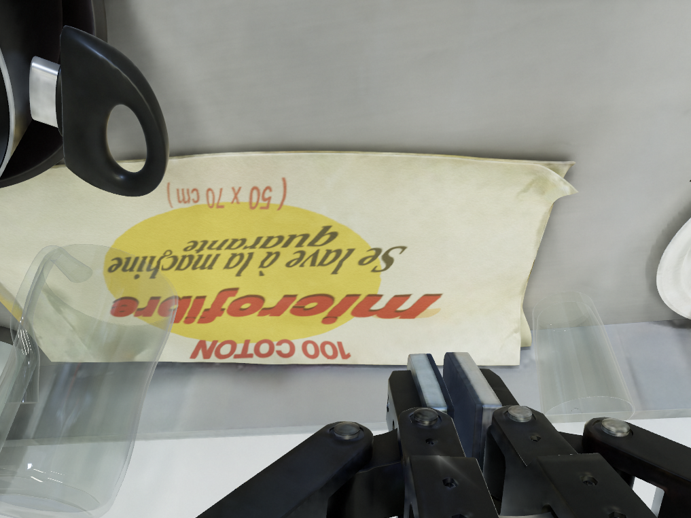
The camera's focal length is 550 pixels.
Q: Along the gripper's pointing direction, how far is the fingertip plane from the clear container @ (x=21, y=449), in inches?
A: 7.2 in ahead.
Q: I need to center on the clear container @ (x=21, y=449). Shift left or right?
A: The answer is left.
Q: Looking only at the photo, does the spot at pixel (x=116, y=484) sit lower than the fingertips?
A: Yes.
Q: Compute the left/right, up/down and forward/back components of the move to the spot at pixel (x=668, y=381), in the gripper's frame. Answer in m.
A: It's 0.288 m right, 0.152 m down and 0.310 m forward.
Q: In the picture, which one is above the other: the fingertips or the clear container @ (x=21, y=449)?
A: The fingertips appear above the clear container @ (x=21, y=449) in the picture.
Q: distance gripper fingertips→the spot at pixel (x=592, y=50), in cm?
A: 27.6 cm away.
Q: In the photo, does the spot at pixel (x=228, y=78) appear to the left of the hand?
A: Yes
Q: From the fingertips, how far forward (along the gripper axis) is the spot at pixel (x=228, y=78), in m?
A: 0.239 m ahead.
